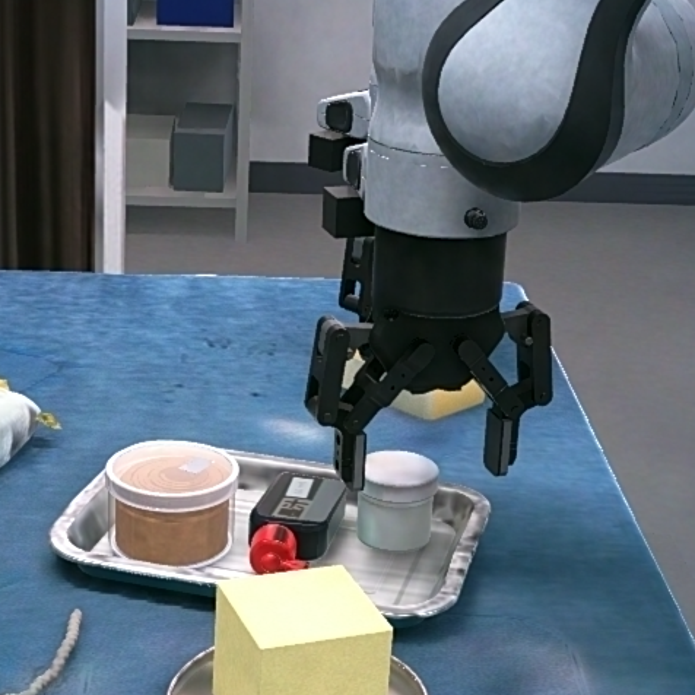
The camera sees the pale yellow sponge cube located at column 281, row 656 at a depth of eighty centimetres.
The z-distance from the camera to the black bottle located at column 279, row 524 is one hundred two centimetres.
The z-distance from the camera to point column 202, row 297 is one hundred fifty centimetres.
